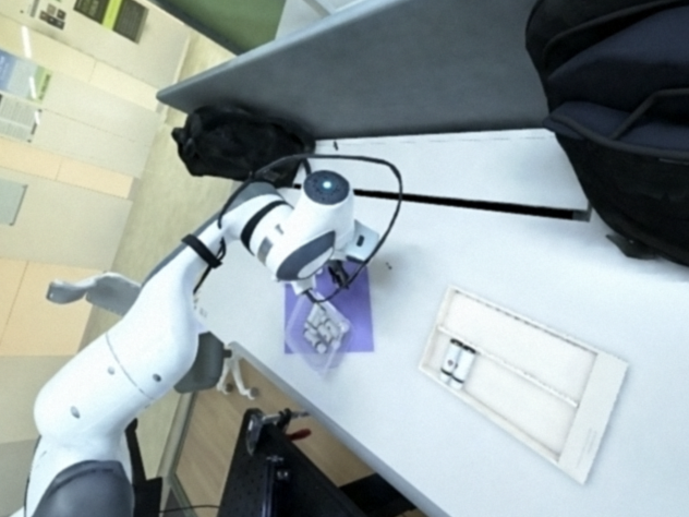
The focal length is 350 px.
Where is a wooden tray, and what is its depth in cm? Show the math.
Position in the image: (517, 361)
Endpoints: (498, 425), (542, 323)
Span in pixels = sqrt((542 - 498)^2 + (425 - 323)^2) = 111 px
True span: about 18.4 cm
Depth = focal length * true span / span in pixels = 350 * 18.4 / 111 = 58.0 cm
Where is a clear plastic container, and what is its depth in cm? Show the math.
Position in the image: (306, 333)
Endpoints: (292, 310), (342, 360)
Span in pixels = sqrt((342 - 292)^2 + (360 - 310)^2) = 71 px
True span: about 18.2 cm
Depth = focal length * true span / span in pixels = 350 * 18.2 / 71 = 89.7 cm
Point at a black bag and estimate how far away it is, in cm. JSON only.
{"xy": [252, 137], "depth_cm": 102.7}
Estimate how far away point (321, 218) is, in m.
0.512
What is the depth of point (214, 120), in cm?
98.8
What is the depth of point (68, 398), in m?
0.396
